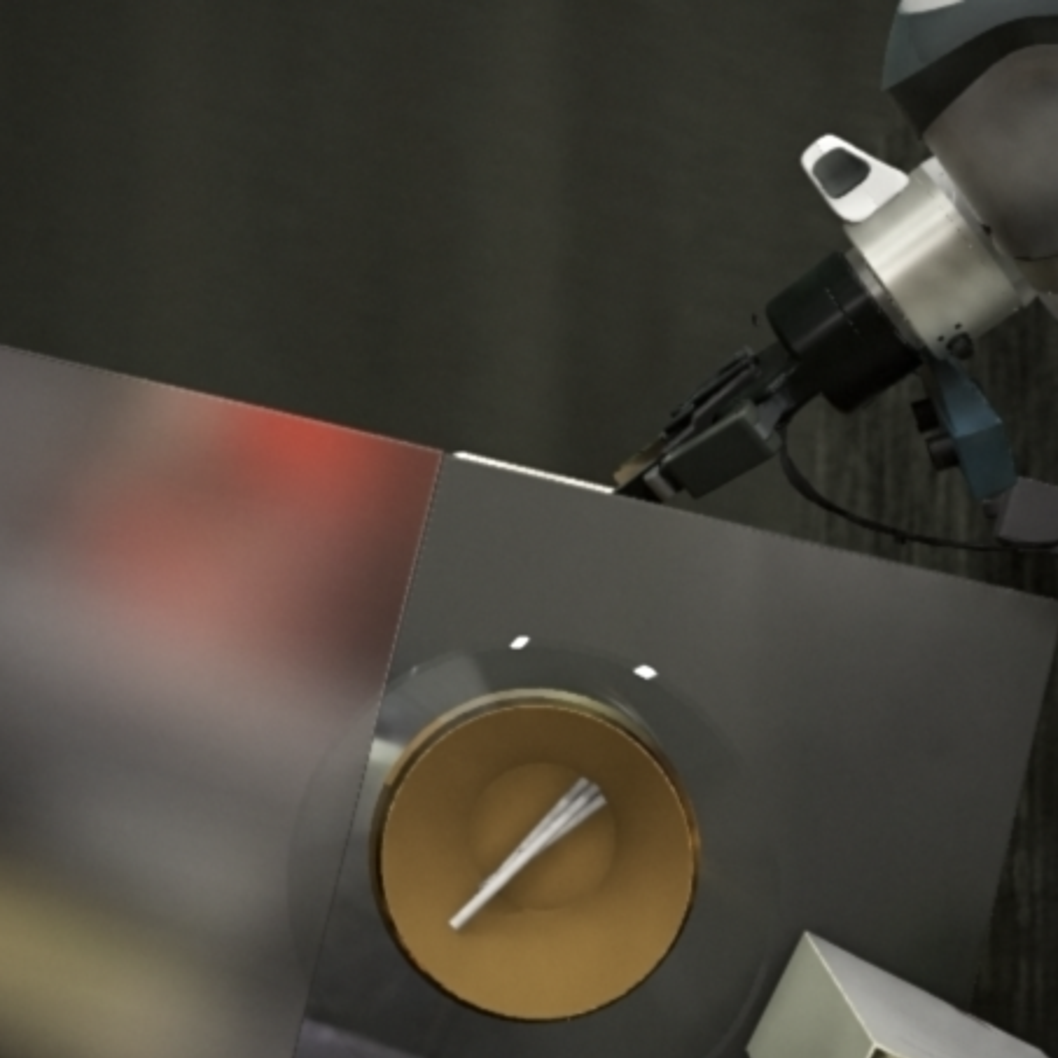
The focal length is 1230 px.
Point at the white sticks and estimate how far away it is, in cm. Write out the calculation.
Pixel: (486, 891)
Edges: (453, 928), (596, 784)
Size in pixels = √((596 − 453)² + (928 − 784)²) = 203 px
Real size ≈ 6.9 cm
Depth = focal length × real size / size in pixels = 1230 × 6.9 / 203 = 41.8 cm
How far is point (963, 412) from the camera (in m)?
0.61
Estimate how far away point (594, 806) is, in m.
0.43
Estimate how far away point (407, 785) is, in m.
0.40
